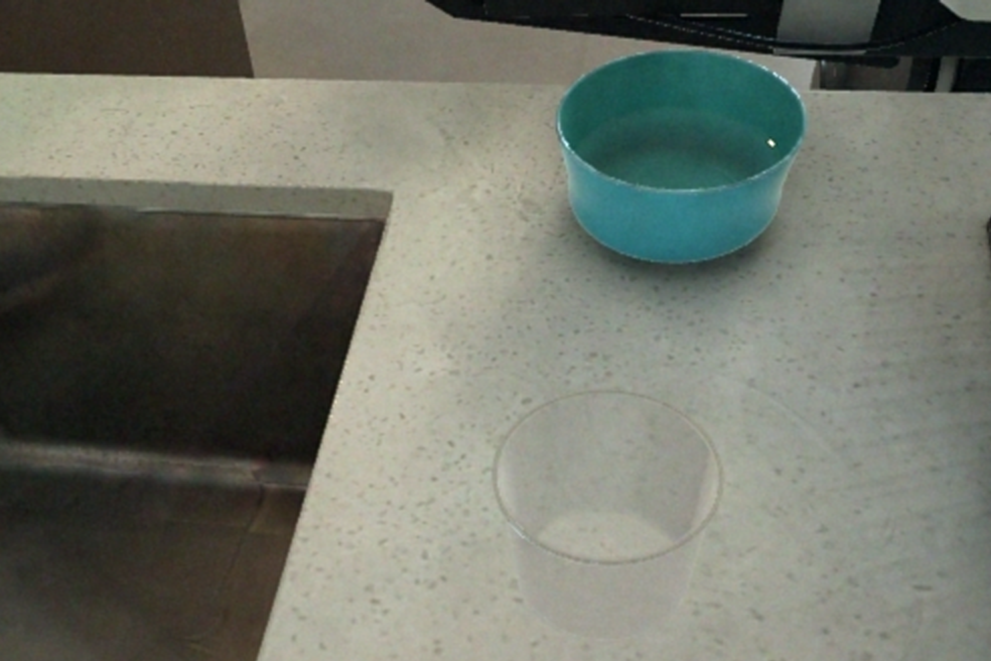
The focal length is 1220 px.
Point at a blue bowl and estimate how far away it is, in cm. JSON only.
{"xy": [677, 131], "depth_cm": 59.4}
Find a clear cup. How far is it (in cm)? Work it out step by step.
Position in the image: (593, 502)
Endpoints: (550, 628), (640, 393)
Apparent size = sqrt((640 - 550)^2 + (628 - 393)^2) = 252 px
True size: about 9.0 cm
Distance from the camera = focal length * true size / apparent size = 1220 * 9.0 / 252 = 43.6 cm
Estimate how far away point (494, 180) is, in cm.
62.1
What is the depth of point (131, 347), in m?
0.74
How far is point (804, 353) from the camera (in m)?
0.52
